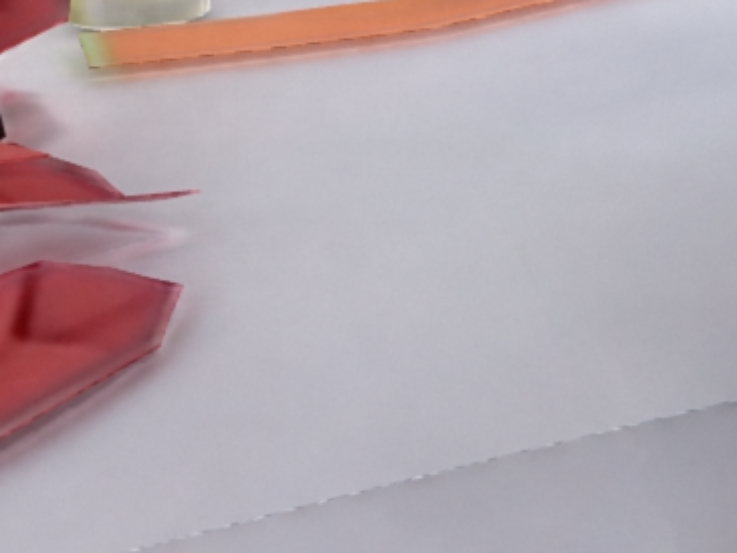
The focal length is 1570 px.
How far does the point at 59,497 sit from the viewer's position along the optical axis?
0.189 metres

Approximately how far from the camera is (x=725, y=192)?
0.250m

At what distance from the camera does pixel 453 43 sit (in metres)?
0.329

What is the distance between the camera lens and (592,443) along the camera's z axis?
0.627ft

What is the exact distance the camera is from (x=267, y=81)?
1.027 feet

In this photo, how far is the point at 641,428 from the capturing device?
0.193 m

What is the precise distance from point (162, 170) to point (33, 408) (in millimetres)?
80

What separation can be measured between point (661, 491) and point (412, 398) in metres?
0.036

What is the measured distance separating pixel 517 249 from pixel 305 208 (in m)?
0.037

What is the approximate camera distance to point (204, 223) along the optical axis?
0.251 metres

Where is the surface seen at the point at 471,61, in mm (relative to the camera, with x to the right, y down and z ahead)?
(21, -44, 317)

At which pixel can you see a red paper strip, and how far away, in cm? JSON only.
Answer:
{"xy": [49, 350], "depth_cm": 20.9}

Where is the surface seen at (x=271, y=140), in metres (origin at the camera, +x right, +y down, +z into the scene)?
(-0.017, -0.024, 0.282)

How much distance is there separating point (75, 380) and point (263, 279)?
0.038 m

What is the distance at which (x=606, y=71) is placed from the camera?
0.305 meters
